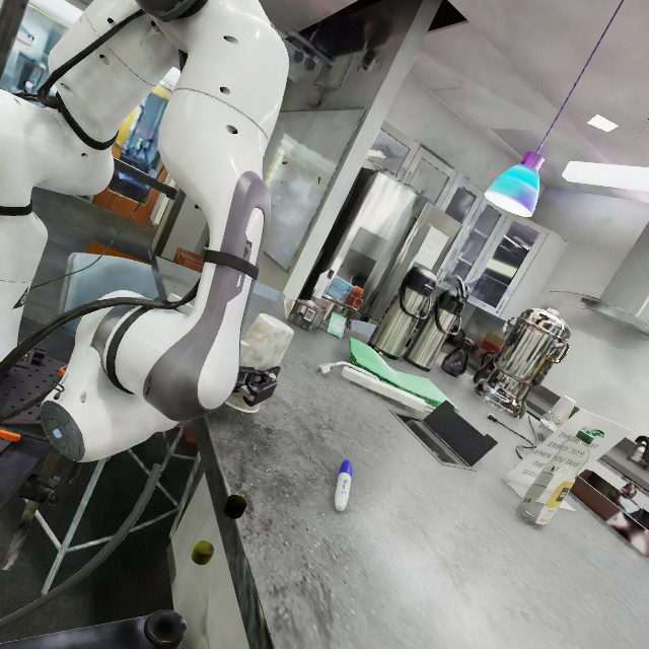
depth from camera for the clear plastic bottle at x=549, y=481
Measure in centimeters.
About 90.3 cm.
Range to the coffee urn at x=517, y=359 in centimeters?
About 187.2 cm.
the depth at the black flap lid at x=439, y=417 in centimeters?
About 122.5 cm.
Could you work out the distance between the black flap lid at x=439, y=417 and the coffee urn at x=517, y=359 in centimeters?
About 81.9 cm.
